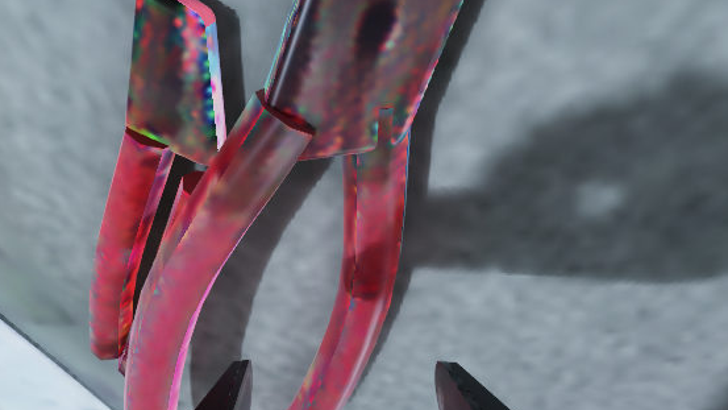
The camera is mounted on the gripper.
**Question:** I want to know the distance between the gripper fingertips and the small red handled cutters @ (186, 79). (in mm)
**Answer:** 57 mm

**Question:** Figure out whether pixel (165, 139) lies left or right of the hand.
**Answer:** left

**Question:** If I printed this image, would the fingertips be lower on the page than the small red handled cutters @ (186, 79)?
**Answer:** yes

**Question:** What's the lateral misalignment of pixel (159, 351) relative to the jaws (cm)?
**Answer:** 3.7 cm to the left

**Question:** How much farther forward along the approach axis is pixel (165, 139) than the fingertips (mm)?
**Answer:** 20 mm

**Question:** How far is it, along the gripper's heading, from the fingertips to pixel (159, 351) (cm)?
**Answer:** 1.8 cm

